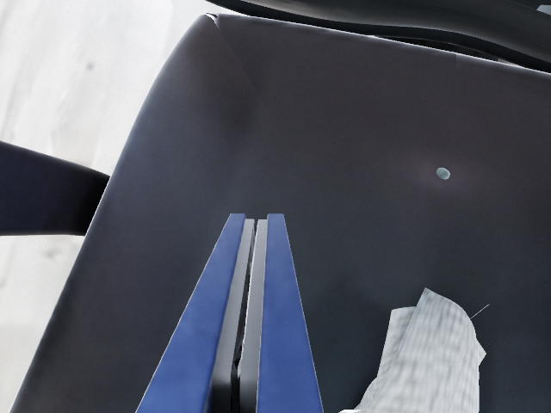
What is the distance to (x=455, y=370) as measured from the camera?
0.194 metres

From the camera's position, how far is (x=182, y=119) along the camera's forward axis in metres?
0.303

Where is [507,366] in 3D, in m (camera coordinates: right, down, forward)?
(0.157, 0.108, 0.262)

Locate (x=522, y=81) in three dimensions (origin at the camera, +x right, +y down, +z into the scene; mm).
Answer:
(208, -106, 326)

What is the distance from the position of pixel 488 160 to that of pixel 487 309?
115mm

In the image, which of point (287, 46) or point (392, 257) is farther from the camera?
point (287, 46)

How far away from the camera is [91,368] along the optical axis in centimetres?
24.4

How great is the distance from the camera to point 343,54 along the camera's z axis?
0.337m

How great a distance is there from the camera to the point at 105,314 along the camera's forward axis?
0.253 metres

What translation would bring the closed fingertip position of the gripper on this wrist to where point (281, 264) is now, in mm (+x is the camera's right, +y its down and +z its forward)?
(5, -5, -28)

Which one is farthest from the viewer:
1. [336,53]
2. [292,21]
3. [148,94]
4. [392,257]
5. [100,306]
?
[292,21]

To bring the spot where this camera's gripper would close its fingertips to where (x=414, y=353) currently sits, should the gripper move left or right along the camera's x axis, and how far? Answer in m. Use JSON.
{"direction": "right", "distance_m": 0.077}

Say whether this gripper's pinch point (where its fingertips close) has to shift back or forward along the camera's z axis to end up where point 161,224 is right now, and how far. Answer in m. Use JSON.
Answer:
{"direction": "forward", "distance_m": 0.182}

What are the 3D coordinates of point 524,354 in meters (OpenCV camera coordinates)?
(0.170, 0.101, 0.264)

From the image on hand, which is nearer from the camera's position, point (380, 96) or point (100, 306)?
point (100, 306)

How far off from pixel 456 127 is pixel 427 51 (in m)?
0.077

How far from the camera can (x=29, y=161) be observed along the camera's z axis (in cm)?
24.9

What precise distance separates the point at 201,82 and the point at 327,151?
117mm

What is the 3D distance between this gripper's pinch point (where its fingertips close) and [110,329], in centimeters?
19.9

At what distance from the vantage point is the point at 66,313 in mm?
250

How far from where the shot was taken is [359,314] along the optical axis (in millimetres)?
273

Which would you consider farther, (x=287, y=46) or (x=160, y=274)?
(x=287, y=46)

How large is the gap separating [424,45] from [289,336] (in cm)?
42.9

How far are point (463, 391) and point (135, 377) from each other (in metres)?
0.192

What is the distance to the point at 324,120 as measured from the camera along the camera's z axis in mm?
317

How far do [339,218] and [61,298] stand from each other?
0.201 meters

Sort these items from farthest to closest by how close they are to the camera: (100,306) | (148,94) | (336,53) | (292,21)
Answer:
1. (292,21)
2. (336,53)
3. (148,94)
4. (100,306)
